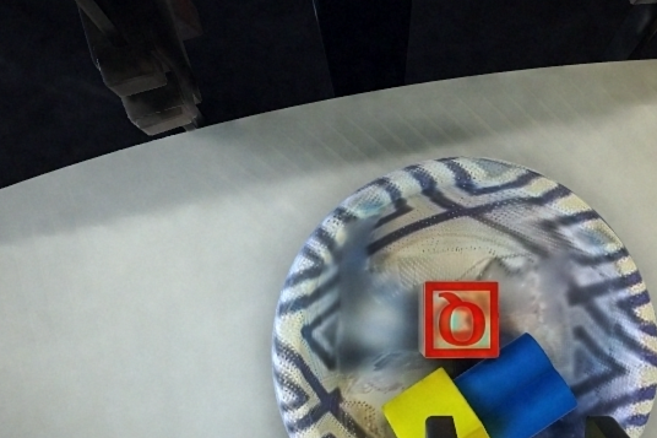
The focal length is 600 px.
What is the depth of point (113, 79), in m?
0.19
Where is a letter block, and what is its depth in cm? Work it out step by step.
Position in the image: (441, 334)
Edge pixels: (418, 319), (498, 319)
Size in pixels = 498 − 418 = 80 px
Actual size ≈ 3.4 cm
Distance = focal length × actual size ÷ size in pixels = 600 × 3.4 ÷ 80 = 25.5 cm
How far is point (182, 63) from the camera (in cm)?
23.1
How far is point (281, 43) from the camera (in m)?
1.03
